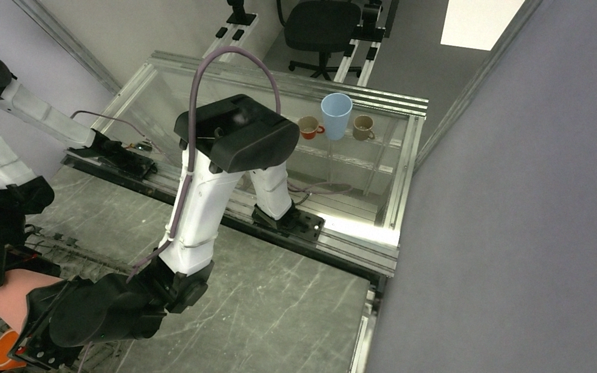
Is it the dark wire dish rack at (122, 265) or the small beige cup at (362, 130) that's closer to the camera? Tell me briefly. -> The dark wire dish rack.
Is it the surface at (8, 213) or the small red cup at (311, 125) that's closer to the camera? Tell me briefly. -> The surface at (8, 213).
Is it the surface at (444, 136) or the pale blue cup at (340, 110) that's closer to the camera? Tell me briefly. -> The surface at (444, 136).
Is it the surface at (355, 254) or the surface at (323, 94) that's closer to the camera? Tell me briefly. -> The surface at (355, 254).
